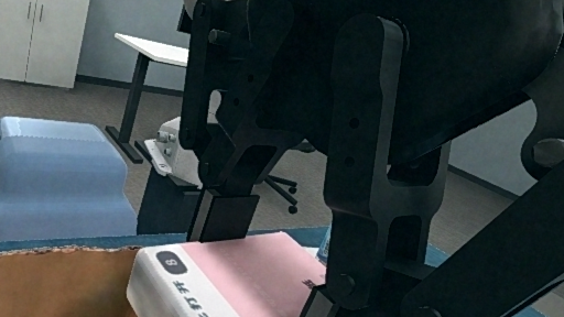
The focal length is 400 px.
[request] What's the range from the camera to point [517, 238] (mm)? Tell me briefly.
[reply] 84 mm or so.
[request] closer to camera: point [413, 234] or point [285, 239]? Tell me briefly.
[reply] I'd say point [413, 234].
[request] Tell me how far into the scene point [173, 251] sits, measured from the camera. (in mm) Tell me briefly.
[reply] That's 135 mm.
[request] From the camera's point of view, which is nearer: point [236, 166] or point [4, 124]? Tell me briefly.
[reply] Point [236, 166] is nearer.
